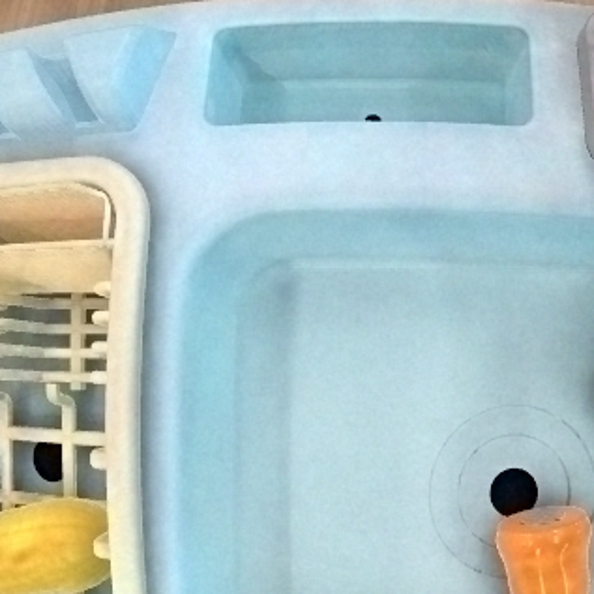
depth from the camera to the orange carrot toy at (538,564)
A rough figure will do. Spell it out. seven inches
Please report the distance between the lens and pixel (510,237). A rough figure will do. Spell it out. seven inches
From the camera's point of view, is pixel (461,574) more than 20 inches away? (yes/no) no
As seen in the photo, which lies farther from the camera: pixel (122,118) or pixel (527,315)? pixel (527,315)
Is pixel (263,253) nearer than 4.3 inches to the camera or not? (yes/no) no
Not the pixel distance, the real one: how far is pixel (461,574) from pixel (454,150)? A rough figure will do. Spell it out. six inches
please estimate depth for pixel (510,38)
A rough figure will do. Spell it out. seven inches
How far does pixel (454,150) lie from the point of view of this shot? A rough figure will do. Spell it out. six inches
